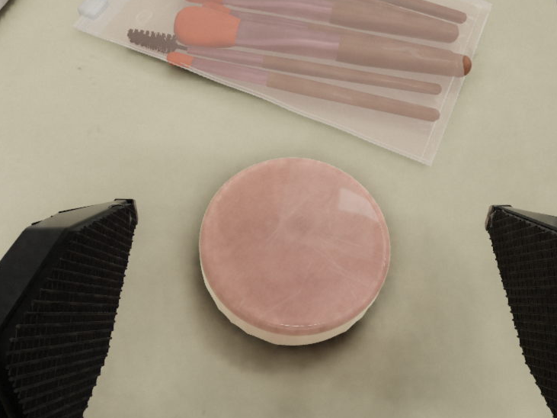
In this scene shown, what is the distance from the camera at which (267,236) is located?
0.452 ft

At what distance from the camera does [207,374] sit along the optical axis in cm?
13.7

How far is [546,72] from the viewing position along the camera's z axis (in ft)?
0.626

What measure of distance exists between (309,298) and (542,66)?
13.9 centimetres

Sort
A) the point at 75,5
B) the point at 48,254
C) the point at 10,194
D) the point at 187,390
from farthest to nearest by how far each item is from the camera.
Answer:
the point at 75,5
the point at 10,194
the point at 187,390
the point at 48,254

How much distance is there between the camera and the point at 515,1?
208mm

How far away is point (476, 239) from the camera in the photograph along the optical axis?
158 mm

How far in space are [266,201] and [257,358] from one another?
0.147ft

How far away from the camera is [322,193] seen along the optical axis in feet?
0.474

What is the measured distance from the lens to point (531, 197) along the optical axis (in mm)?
166

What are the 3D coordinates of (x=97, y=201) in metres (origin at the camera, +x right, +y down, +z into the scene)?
(-0.059, -0.002, 0.159)

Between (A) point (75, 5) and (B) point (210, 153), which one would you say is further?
(A) point (75, 5)

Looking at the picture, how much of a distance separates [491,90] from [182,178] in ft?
0.393

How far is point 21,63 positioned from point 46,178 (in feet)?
0.173

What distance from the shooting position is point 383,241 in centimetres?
13.9

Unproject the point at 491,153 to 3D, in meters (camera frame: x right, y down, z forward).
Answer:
(0.075, -0.019, 0.173)

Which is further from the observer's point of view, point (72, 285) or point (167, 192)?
point (167, 192)

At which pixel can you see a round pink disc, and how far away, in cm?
[316,247], 13.7 cm
